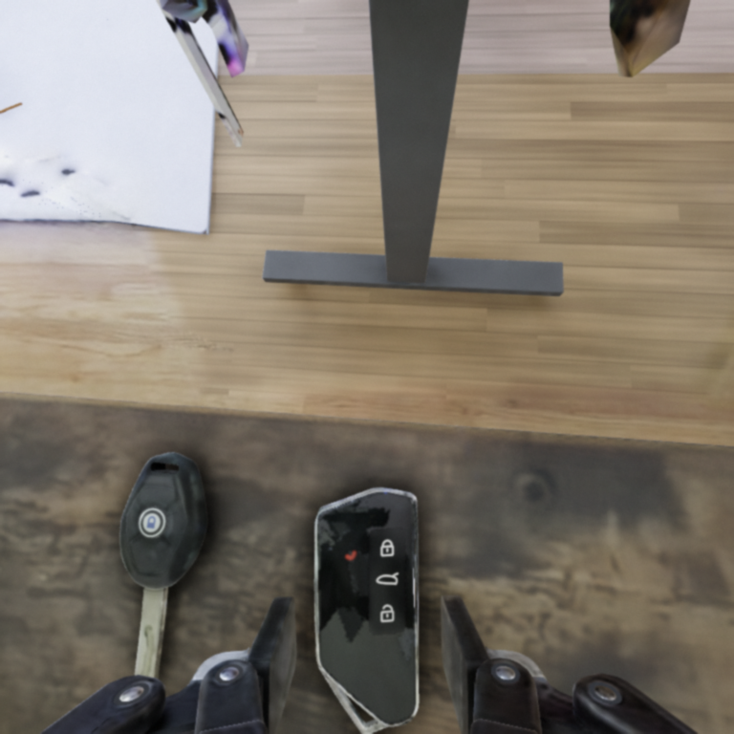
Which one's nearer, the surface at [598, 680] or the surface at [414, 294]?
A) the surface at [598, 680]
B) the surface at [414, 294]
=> A
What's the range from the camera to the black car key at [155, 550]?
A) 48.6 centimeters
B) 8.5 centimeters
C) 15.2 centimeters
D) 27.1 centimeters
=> C
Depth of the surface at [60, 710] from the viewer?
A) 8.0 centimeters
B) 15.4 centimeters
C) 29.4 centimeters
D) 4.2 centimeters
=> B
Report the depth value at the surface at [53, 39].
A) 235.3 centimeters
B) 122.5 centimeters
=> B
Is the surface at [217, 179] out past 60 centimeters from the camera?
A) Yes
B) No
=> A
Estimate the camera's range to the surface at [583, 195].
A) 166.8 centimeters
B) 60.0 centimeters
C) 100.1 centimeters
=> C
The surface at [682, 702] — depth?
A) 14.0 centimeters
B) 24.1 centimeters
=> A
